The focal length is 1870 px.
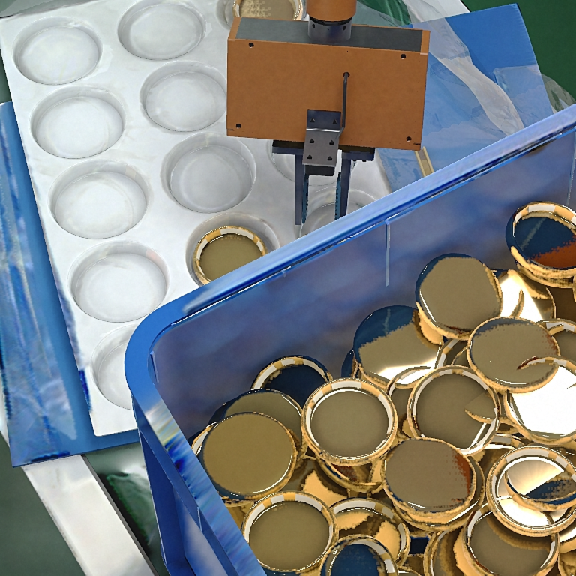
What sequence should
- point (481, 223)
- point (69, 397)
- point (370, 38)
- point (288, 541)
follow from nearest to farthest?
point (288, 541), point (481, 223), point (370, 38), point (69, 397)

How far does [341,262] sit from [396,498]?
17.2cm

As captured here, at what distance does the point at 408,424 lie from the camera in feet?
4.413

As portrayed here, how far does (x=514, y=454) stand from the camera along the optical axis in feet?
4.266

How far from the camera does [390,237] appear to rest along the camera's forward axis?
1328 mm

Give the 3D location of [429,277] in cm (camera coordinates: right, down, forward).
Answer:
(10.3, -0.7, 136.3)

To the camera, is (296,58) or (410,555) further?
(296,58)

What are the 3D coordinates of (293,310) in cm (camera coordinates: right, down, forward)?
(0.4, 1.6, 133.8)

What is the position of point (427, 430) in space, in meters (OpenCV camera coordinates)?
(0.099, 0.101, 1.328)

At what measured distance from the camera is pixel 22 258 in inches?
65.44

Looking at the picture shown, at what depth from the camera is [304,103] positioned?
1.489 m

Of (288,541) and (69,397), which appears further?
(69,397)

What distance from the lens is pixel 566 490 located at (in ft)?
4.218

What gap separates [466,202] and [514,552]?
0.253 metres

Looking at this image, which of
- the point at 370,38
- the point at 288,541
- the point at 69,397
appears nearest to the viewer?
the point at 288,541

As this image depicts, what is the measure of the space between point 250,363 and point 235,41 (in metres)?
0.269

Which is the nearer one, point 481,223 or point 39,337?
point 481,223

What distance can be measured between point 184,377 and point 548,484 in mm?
267

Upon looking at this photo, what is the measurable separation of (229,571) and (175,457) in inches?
3.25

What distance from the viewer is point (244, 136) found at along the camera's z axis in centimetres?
151.1

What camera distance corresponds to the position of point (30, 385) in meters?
1.597

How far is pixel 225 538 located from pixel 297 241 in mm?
227

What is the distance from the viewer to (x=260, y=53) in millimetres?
1469
